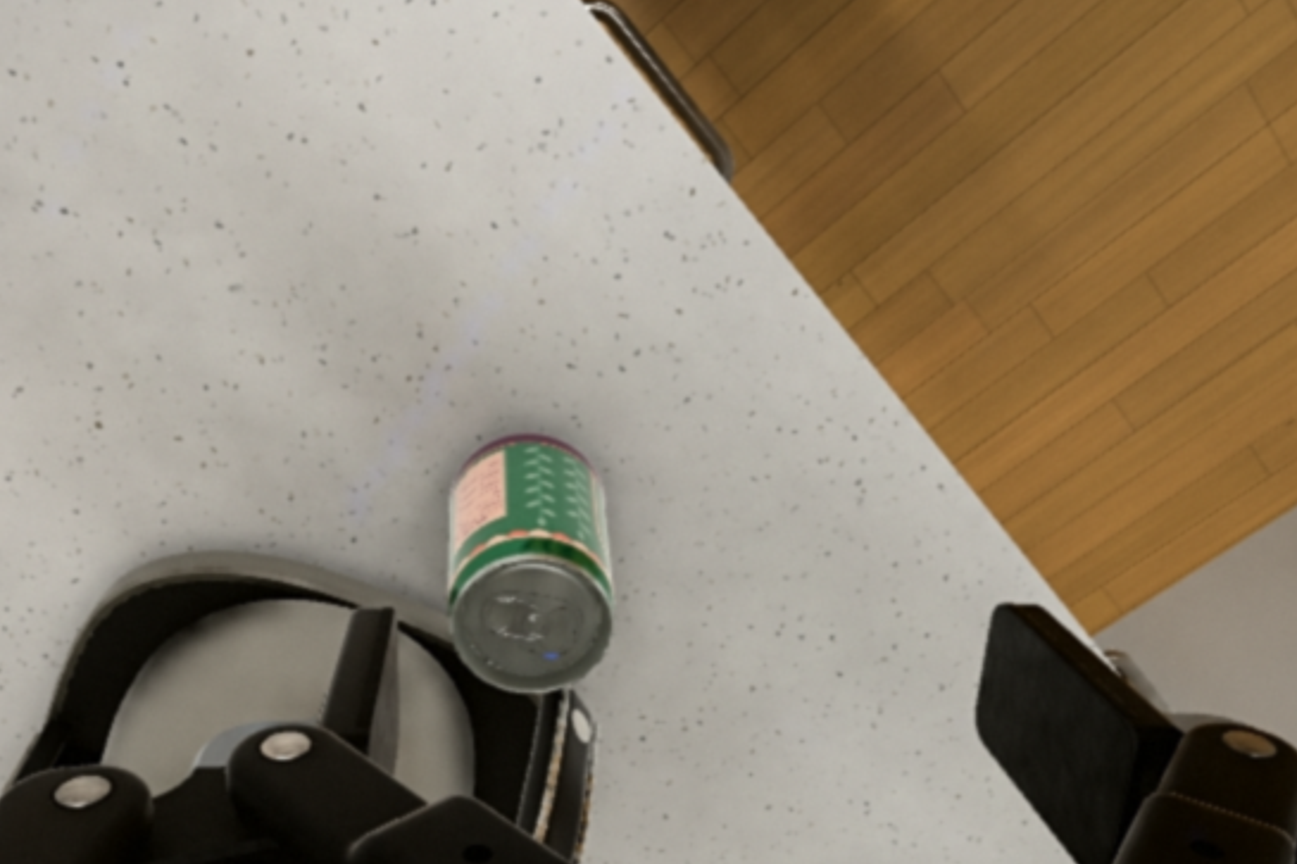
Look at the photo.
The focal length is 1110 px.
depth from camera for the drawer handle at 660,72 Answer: 17.5 inches
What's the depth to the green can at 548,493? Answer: 14.4 inches
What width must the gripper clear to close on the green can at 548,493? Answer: 2.0 inches
